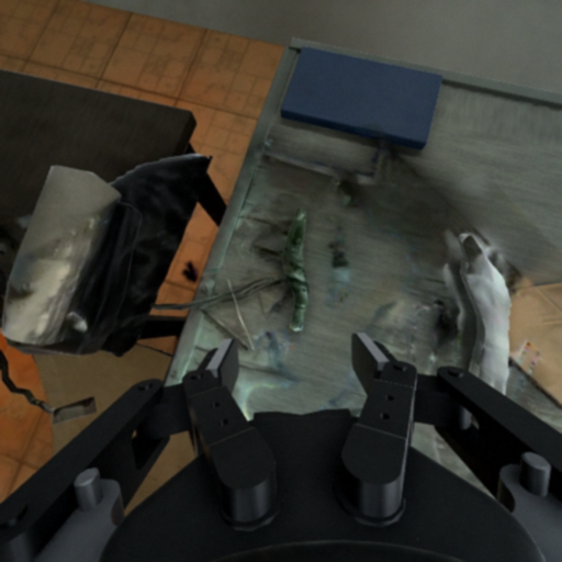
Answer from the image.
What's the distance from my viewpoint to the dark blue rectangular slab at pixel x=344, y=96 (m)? About 0.322 meters
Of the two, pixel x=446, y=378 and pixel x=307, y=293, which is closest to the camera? Pixel x=446, y=378
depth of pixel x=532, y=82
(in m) About 1.015 meters
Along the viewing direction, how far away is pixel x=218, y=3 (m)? About 1.098 meters
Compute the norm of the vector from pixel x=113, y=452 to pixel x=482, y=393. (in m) About 0.116 meters
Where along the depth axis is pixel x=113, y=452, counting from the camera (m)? About 0.076 meters
